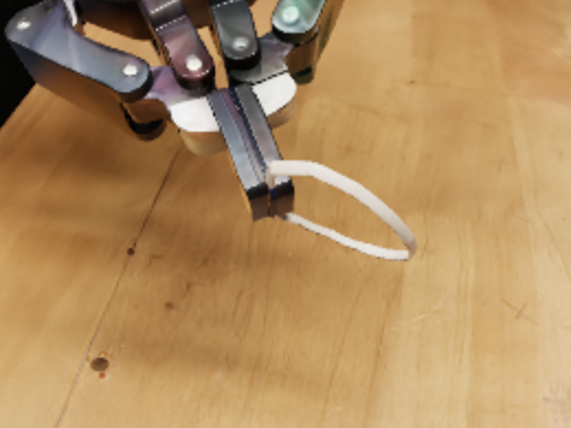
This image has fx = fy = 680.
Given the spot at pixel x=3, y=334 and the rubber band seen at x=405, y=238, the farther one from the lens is the spot at pixel x=3, y=334.
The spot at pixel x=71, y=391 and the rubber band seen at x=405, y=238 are 20.2 centimetres apart.
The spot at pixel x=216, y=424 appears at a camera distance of 29.5 centimetres.
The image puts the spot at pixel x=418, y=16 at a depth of 60.2 centimetres.
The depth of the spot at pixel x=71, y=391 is 30.5 centimetres.
